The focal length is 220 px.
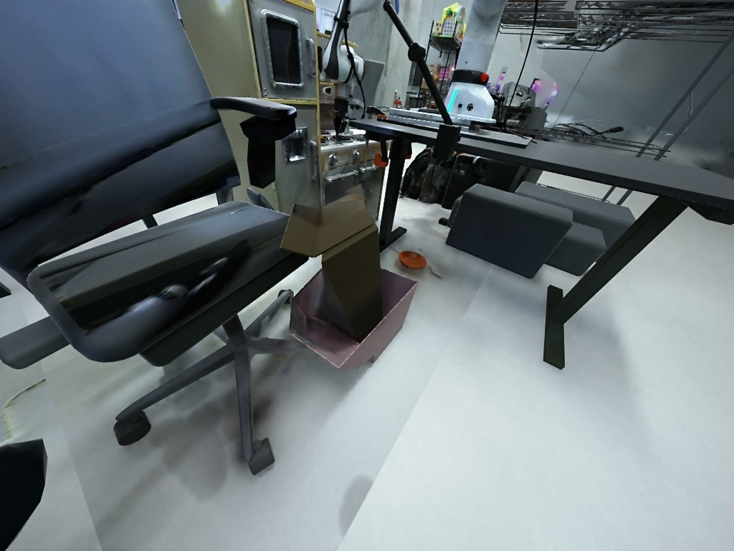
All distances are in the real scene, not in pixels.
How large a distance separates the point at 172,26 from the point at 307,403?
3.283ft

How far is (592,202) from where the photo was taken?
66.87 inches

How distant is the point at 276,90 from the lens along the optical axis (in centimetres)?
79.4

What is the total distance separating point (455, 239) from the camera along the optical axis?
1.56 metres

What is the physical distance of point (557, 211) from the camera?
1.27 m

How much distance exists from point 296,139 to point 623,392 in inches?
66.66

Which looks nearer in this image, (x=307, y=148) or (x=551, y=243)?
(x=307, y=148)

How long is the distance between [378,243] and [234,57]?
79.0 cm

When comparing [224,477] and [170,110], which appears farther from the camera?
[224,477]

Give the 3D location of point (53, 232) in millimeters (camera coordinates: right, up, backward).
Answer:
(-560, 77, -401)

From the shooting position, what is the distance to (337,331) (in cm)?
86.8

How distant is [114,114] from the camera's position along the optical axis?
0.43 meters

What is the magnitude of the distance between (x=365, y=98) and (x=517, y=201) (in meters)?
2.20

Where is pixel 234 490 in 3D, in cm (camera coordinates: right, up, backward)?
(-33.7, -54.7, -57.2)

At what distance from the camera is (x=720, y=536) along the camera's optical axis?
596 millimetres

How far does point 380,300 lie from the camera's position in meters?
0.84

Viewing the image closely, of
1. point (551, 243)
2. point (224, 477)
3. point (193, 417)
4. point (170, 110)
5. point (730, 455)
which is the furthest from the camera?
point (551, 243)
